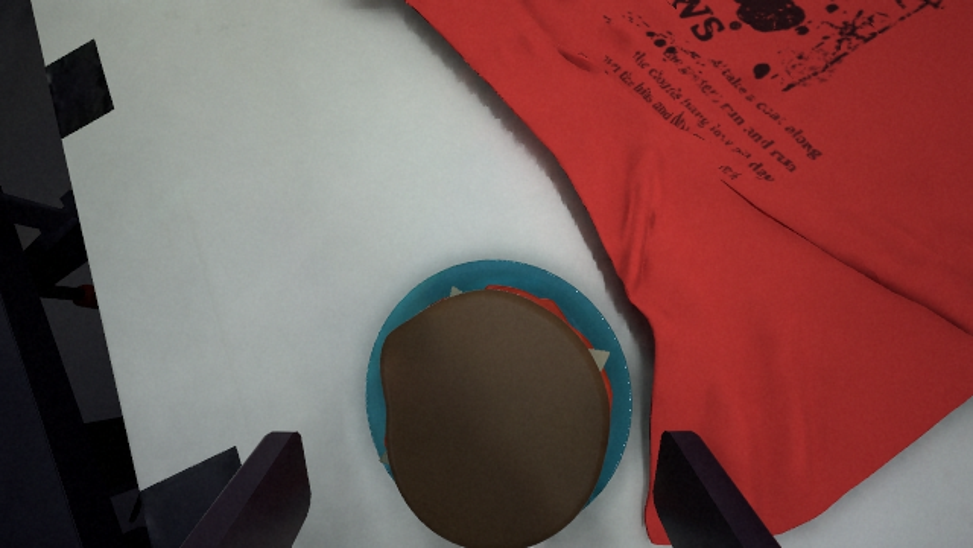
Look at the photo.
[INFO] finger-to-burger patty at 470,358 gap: 2.2 cm
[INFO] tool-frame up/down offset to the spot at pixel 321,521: down 7.6 cm
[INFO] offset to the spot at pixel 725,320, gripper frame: right 8.8 cm / up 0.8 cm / forward 5.1 cm
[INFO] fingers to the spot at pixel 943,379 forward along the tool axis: 3.4 cm
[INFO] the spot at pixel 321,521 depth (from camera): 15.9 cm
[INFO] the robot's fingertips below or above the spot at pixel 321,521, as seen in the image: above
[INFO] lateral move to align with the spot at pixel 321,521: left 6.6 cm
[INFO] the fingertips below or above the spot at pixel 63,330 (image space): below
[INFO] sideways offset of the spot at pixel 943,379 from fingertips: right 15.4 cm
